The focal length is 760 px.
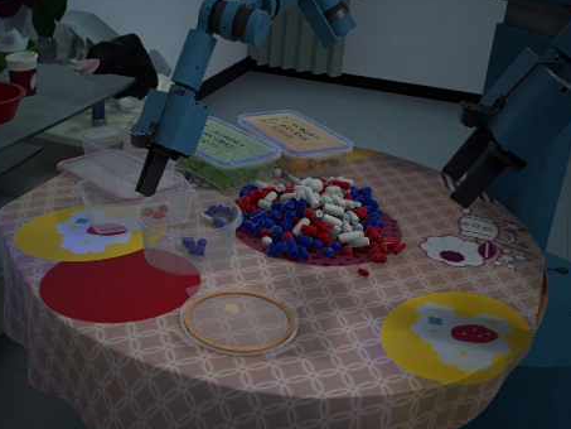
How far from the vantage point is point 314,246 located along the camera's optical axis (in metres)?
1.167

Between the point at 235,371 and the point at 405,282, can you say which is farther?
the point at 405,282

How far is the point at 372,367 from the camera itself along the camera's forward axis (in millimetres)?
918

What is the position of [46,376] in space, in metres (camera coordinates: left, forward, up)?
(0.323, 1.007, -0.219)

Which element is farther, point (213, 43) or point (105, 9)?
point (105, 9)

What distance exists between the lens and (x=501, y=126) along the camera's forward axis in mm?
806

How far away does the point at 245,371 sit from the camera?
888 mm

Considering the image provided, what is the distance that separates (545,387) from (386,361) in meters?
0.639

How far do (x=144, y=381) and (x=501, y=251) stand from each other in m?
0.633

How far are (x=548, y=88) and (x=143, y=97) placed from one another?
58.24 inches

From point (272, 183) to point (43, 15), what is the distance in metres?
0.975

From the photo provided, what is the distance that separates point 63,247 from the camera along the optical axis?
3.674ft

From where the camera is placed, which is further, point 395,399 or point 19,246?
point 19,246

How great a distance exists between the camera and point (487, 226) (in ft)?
4.334

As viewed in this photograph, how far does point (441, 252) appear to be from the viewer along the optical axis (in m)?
1.214

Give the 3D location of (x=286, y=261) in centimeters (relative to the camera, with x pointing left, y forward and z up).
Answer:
(-0.2, 114.2, -7.1)

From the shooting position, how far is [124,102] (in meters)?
2.012
